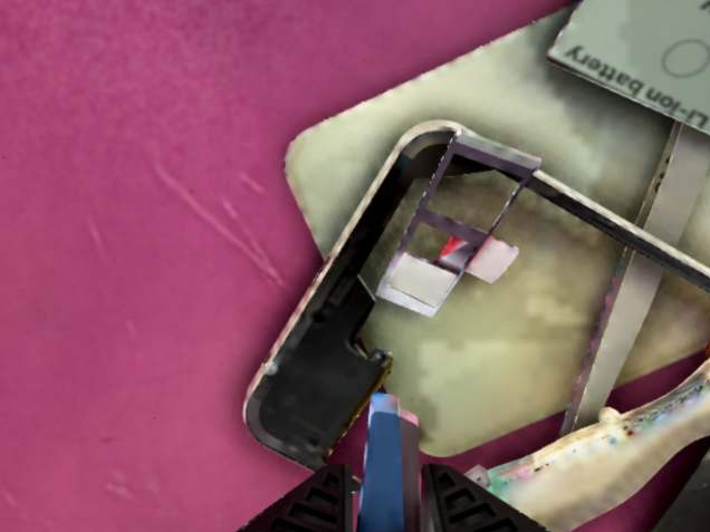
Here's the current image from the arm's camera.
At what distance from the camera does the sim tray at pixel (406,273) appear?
The picture puts the sim tray at pixel (406,273) at a depth of 21.8cm.
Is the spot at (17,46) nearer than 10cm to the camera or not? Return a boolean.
False
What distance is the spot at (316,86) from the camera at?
Relative to the camera, the spot at (316,86) sits at a depth of 21.4cm.
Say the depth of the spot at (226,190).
The z-distance from the camera to the spot at (226,190) is 21.9cm.
